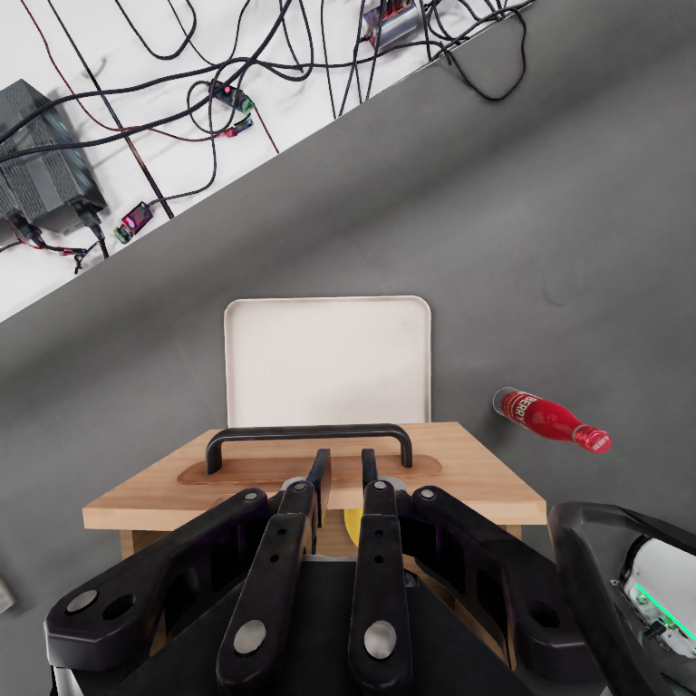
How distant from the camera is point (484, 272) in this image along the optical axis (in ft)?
1.530

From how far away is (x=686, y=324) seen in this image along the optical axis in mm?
458

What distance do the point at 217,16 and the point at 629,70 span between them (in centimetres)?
74.7

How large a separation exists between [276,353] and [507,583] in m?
0.460

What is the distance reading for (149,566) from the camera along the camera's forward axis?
71 millimetres

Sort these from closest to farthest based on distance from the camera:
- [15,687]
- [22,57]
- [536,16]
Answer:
[536,16] → [22,57] → [15,687]

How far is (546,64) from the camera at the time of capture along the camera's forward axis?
44.9cm

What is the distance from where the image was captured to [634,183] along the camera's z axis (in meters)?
0.452

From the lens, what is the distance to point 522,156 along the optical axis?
0.457 m

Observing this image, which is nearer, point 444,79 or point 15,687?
point 444,79

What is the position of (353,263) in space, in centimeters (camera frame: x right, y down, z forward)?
(1.1, -15.6, 47.5)

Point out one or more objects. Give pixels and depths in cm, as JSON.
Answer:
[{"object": "red bottle", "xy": [526, 406], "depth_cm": 38.4}]

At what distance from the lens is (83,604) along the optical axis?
0.061m

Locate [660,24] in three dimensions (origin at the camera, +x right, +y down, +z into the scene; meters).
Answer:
(0.534, -0.554, 0.440)

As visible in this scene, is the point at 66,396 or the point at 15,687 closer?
the point at 66,396

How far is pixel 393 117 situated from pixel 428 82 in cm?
8.4

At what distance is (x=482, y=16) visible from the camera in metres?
0.464

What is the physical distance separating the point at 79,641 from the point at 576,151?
0.733 m
